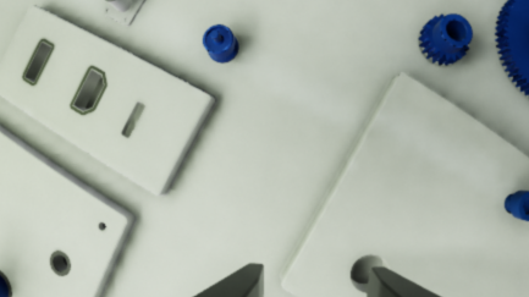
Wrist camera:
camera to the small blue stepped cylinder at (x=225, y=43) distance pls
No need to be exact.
16 centimeters.
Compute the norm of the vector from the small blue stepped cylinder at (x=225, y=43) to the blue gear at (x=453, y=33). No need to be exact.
10 centimeters.
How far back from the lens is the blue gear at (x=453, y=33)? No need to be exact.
17 centimeters.
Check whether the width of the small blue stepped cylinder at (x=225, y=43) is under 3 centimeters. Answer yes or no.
Yes.
